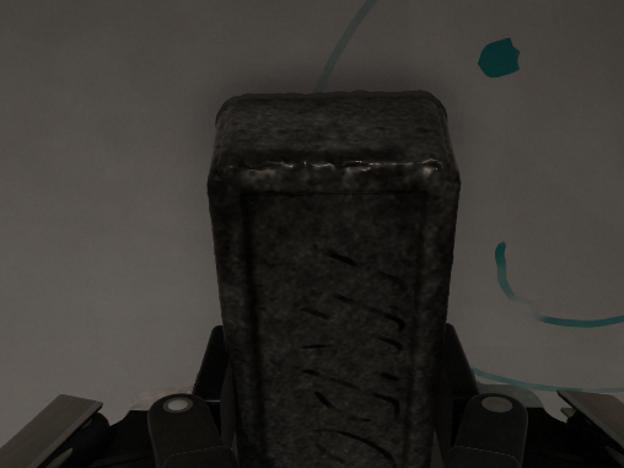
How far is point (14, 397) from where the picture was taken?
Answer:
24.6 centimetres
What's the distance from my viewpoint to point (208, 21)?
Answer:
17.4 centimetres
Give the depth of the grey rectangular block at (315, 319) relative to the camera.
Answer:
17.3 centimetres
Need depth of point (408, 333) from the camera.
Answer:
17.6 centimetres
